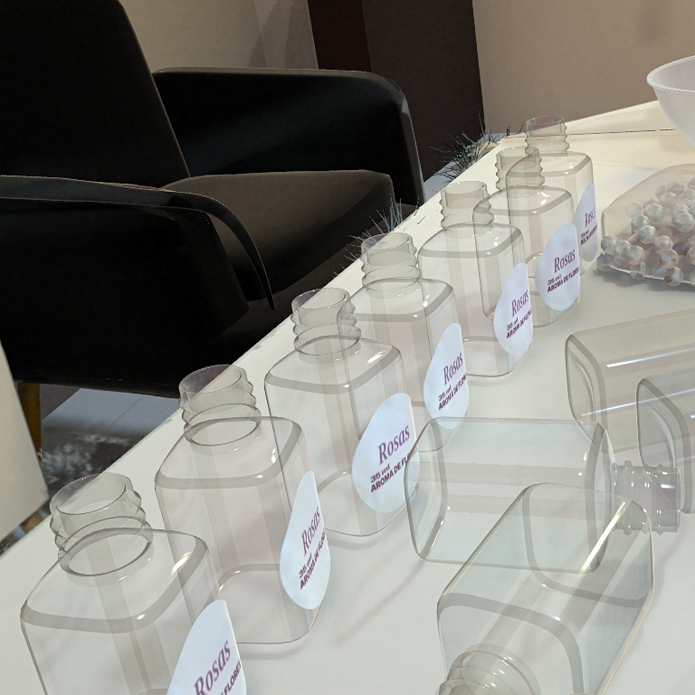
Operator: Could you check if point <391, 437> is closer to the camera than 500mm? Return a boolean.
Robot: true
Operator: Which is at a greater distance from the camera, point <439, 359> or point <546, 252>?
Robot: Seen from the camera, of point <439, 359> and point <546, 252> the further one is point <546, 252>.
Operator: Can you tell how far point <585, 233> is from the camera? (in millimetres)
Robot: The picture puts point <585, 233> at a depth of 387mm.
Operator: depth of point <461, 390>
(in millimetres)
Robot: From the lens, point <461, 390> is about 294mm away.
